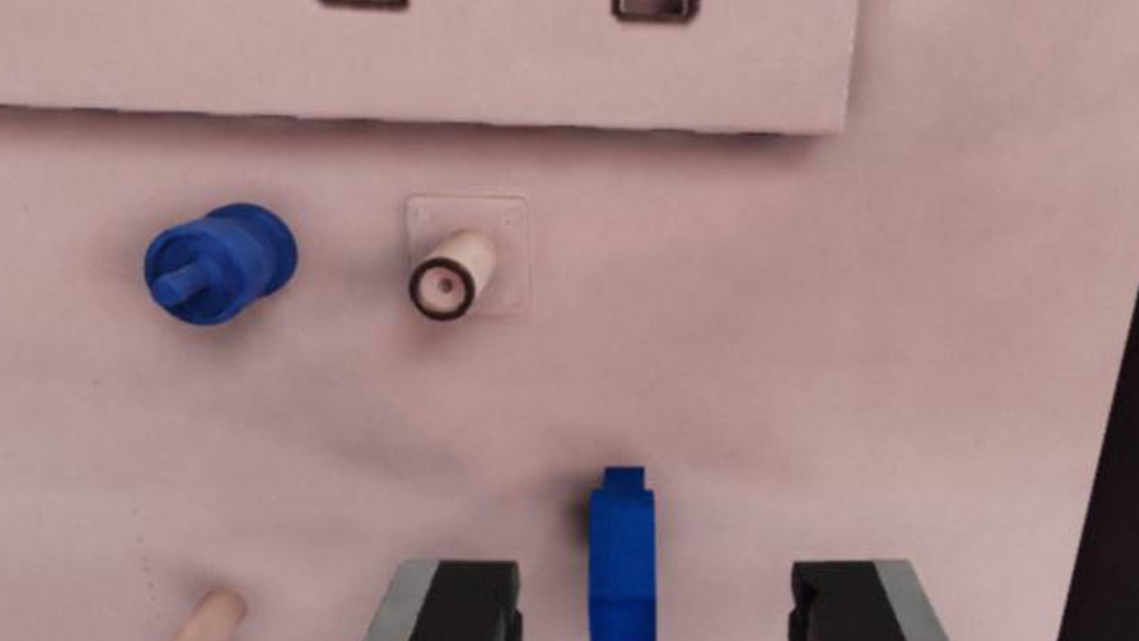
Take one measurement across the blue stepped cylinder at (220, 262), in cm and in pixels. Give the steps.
True size ≈ 1.3 cm
Endpoints: (198, 218), (243, 308)
Size in the image = √((243 - 198)² + (308 - 218)²) = 101 px
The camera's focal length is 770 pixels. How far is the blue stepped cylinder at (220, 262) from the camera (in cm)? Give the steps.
Distance from the camera = focal length · true size / size in the image = 770 · 1.3 / 101 = 9.9 cm
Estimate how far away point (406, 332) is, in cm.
11.7
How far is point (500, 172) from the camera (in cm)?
11.0
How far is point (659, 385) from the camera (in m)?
0.120
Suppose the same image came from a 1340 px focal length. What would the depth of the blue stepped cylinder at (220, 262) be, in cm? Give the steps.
Distance from the camera = focal length · true size / size in the image = 1340 · 1.3 / 101 = 17.2 cm
